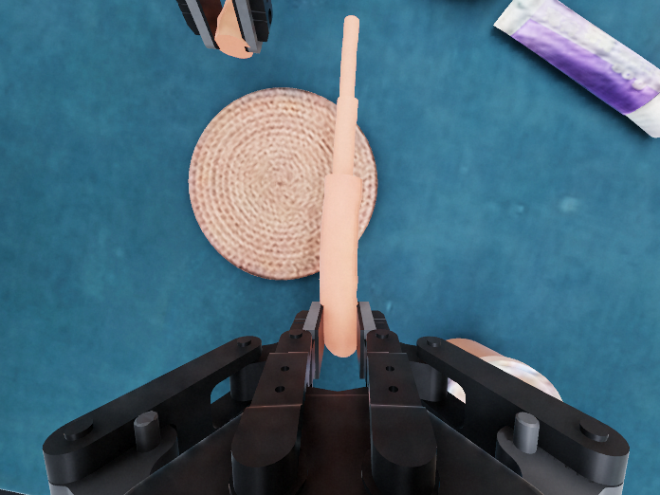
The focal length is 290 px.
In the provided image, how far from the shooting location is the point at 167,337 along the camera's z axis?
267 mm

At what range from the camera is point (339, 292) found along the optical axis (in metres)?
0.145

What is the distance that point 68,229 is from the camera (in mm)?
270

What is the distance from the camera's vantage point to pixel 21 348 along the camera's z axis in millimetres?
274

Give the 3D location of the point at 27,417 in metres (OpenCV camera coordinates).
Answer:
(-0.264, 0.149, 0.274)

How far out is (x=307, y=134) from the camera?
254 millimetres

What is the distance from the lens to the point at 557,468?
6.4 cm

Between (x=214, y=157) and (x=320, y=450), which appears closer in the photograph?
(x=320, y=450)

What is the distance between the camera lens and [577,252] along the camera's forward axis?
249mm

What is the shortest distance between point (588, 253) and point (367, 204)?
0.201m

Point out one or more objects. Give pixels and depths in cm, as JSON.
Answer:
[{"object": "purple toothpaste tube", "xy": [563, 43], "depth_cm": 22.7}]

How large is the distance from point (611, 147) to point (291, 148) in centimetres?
28.1

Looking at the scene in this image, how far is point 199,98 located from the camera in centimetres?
26.3

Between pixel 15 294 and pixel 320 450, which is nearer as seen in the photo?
pixel 320 450

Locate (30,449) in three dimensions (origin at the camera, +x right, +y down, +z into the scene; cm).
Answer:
(-26.1, 17.7, 27.5)

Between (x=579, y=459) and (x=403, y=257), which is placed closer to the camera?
(x=579, y=459)

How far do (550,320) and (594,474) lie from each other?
0.237 metres

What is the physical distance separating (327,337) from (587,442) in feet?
0.337
